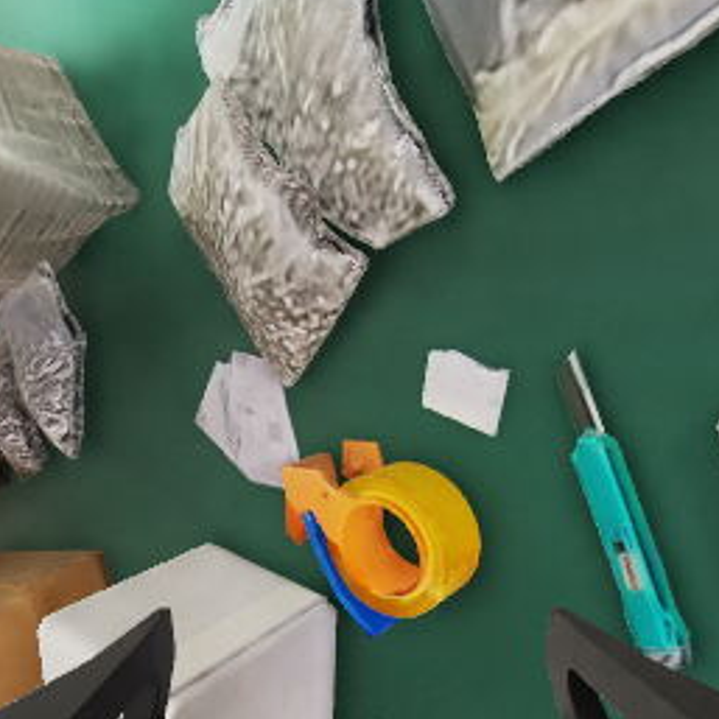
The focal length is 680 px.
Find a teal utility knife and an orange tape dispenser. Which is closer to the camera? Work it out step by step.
Teal utility knife: pixel (639, 586), depth ≈ 40.8 cm
Orange tape dispenser: pixel (449, 538), depth ≈ 45.6 cm
Comparison: 40.8 < 45.6
Closer: teal utility knife
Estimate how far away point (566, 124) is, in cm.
37.5
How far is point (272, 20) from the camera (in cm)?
47.1
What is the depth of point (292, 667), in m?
0.562
